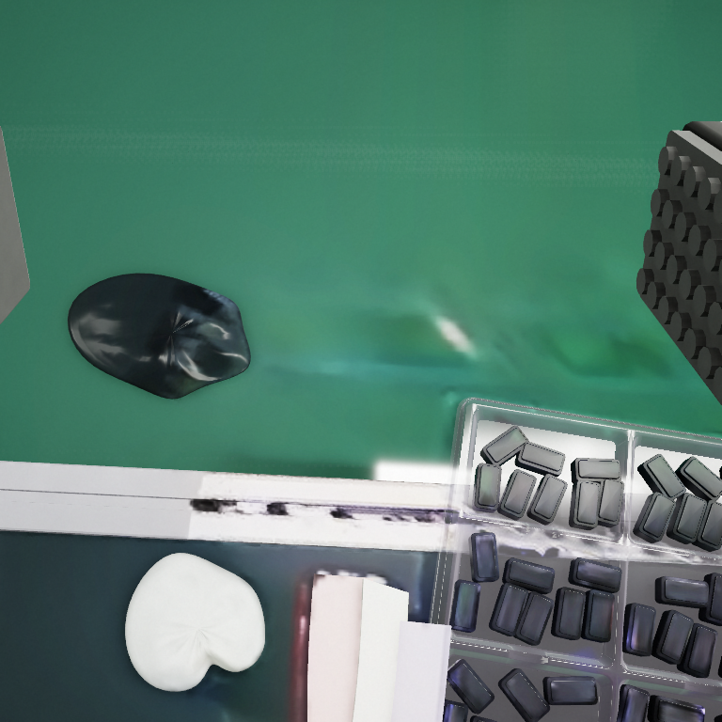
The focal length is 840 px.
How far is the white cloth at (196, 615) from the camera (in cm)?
46.3
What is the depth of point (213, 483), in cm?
50.6
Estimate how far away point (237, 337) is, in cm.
53.8
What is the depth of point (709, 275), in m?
0.084
